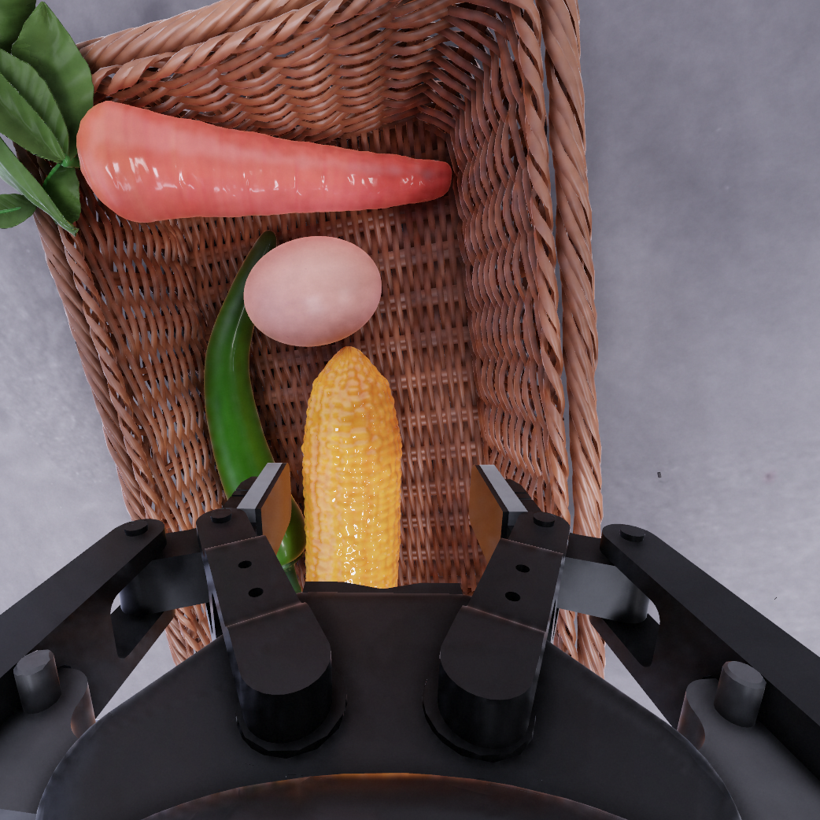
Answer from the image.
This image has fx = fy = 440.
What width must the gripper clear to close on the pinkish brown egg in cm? In reality, the pinkish brown egg is 5 cm wide.
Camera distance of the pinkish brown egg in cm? The pinkish brown egg is at a depth of 16 cm.
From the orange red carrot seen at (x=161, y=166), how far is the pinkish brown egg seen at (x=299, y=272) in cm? A straight line from the orange red carrot seen at (x=161, y=166) to the pinkish brown egg seen at (x=299, y=272) would be 6 cm long.
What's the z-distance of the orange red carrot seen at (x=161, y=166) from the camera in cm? The depth at the orange red carrot seen at (x=161, y=166) is 15 cm.
